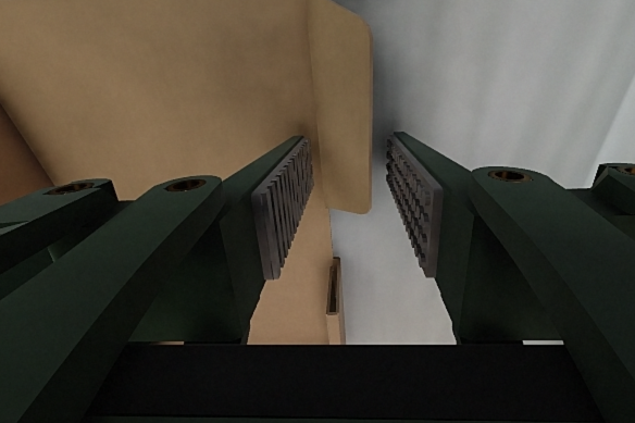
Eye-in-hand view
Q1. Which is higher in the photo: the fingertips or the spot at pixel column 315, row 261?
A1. In the photo, the fingertips appear higher than the spot at pixel column 315, row 261.

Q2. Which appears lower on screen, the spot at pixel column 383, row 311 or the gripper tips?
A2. In the photo, the spot at pixel column 383, row 311 appears lower than the gripper tips.

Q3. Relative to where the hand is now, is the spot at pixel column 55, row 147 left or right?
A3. Left, judging by the image.

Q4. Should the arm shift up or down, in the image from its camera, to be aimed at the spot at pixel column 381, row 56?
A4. Up, as the camera sees it.

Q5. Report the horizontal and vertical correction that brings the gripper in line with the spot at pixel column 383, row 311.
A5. Translate 2.5 cm to the right and 11.9 cm down.

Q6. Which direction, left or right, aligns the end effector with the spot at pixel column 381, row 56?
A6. Should be right.

